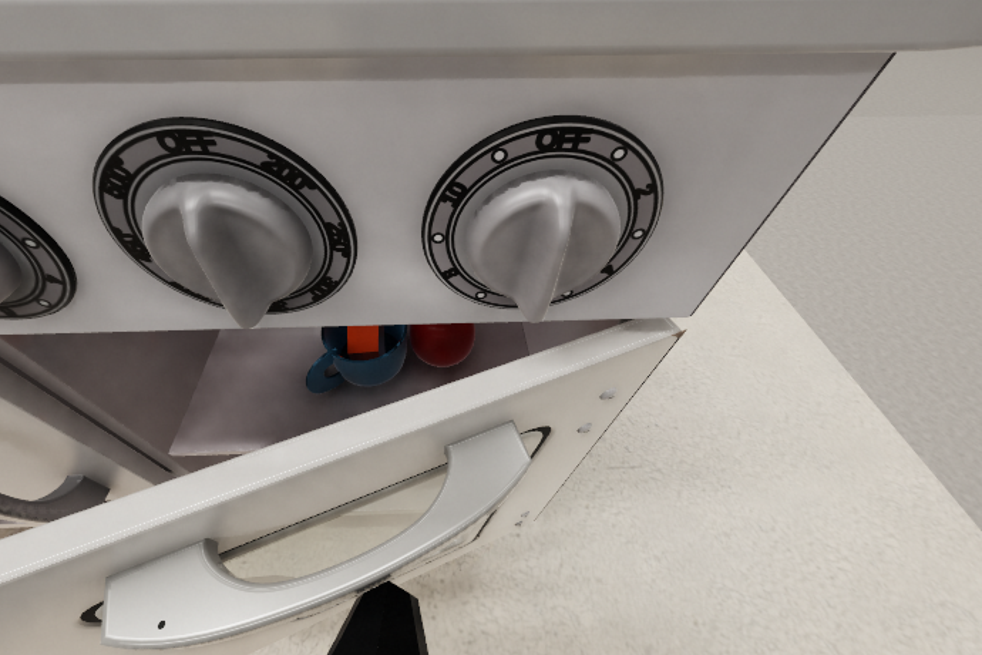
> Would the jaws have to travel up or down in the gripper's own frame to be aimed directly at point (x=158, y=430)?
It's up.
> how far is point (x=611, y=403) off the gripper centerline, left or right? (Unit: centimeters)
About 9.1 cm to the right, I think.
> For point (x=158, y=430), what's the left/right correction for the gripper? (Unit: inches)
Roughly 5.9 in to the left for point (x=158, y=430).
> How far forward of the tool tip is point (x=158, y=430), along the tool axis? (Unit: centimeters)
11.4 cm.
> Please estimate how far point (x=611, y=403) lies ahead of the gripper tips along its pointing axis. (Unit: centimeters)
5.4 cm or so.
